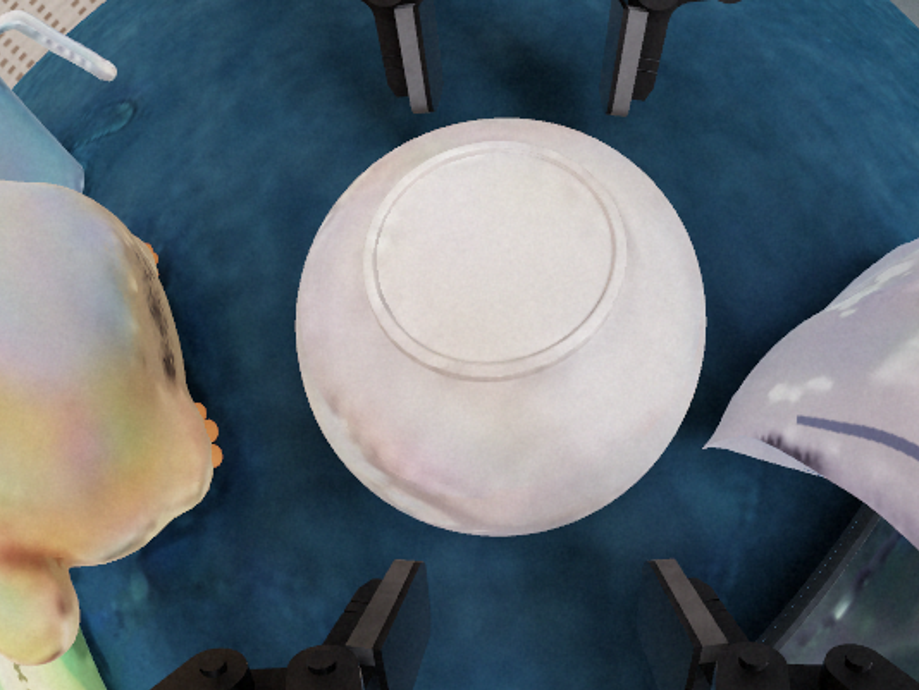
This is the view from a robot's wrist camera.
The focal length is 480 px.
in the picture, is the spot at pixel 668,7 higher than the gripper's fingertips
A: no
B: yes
B
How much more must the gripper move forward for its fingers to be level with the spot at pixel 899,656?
12 millimetres
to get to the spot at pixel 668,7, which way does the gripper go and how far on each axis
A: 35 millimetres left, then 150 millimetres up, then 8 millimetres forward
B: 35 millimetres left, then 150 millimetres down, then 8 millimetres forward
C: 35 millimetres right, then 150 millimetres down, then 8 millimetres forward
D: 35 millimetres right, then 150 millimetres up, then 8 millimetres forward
D
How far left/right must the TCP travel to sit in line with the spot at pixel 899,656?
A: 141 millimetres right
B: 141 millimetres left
A
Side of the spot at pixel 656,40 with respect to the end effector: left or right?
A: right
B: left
A
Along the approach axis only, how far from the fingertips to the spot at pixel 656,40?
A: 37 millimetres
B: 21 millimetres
B
